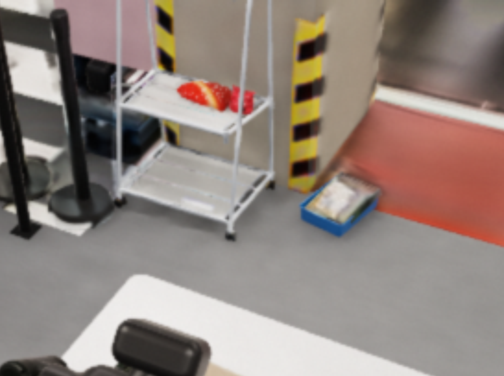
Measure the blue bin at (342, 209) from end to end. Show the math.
Real size: about 27.4 cm
Endpoints: (314, 225), (365, 182)
Size in pixels = sqrt((365 - 314)^2 + (225 - 182)^2) = 67 px
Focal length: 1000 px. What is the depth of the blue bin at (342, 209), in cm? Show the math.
Distance = focal length * real size / size in pixels = 1000 * 27.4 / 67 = 409.0 cm
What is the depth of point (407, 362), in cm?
353.1
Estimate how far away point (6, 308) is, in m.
3.880
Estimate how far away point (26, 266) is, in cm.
405.9
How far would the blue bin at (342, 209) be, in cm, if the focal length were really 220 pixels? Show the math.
Distance = focal length * real size / size in pixels = 220 * 27.4 / 67 = 90.0 cm
